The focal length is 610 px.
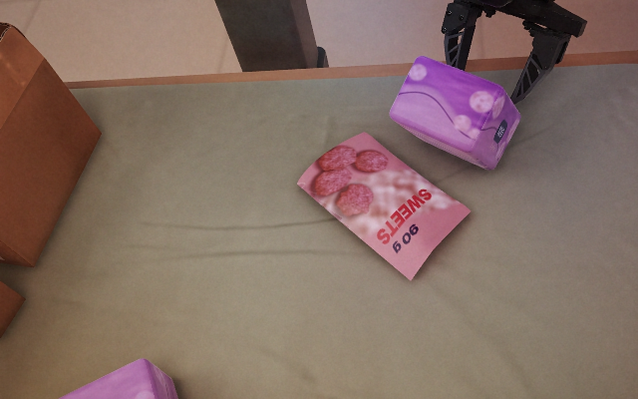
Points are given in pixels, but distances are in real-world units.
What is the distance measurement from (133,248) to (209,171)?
131 millimetres

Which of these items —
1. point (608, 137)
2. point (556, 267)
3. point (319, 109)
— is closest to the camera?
point (556, 267)

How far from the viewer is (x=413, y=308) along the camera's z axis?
61.4 centimetres

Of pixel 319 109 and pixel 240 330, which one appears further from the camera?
pixel 319 109

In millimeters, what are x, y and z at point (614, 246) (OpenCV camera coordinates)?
(296, 47, 611)

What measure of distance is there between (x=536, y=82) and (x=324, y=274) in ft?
0.983

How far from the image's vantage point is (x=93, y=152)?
2.667 feet

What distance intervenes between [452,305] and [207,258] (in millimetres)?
273

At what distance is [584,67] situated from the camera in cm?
74.1

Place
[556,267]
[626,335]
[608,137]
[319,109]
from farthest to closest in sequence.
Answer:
[319,109] → [608,137] → [556,267] → [626,335]

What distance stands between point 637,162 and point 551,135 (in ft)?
0.304

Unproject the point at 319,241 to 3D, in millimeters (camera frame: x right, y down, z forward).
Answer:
(1, 47, 676)

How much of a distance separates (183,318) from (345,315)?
17.5cm

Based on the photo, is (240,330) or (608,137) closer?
(240,330)

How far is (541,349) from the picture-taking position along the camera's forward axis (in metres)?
0.570

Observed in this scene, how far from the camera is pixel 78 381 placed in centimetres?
63.8

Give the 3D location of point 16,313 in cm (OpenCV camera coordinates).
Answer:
(-34.4, 13.0, 69.5)

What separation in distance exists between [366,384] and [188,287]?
0.224m

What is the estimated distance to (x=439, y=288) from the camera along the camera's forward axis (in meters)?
0.621

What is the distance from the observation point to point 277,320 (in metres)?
0.634

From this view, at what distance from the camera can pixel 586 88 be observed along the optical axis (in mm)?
723

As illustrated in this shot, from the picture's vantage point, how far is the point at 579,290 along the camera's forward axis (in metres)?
0.594

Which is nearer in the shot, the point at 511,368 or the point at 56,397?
the point at 511,368
